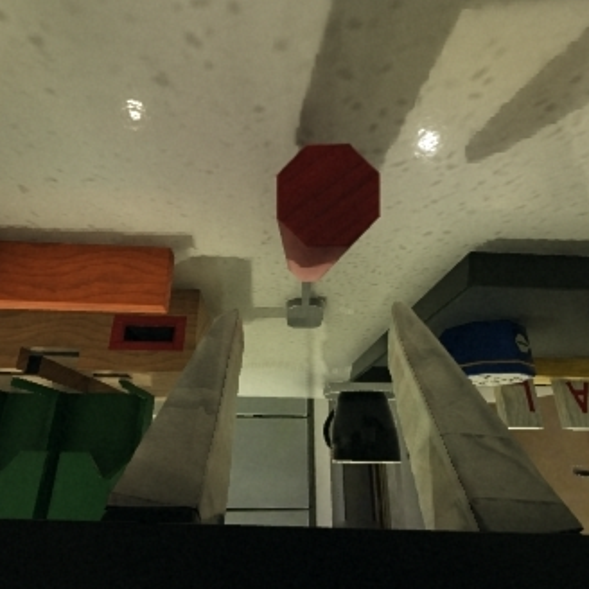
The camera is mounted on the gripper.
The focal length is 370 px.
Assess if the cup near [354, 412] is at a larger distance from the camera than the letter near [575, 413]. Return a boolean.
true
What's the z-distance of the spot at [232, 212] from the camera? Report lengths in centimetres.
That's 15.1 cm.
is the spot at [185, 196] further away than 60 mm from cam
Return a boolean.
true
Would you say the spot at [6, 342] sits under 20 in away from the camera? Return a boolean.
true
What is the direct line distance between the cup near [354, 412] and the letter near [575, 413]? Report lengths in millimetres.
It comes to 225 mm.
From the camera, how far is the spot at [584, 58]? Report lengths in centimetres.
Approximately 9.6 cm.
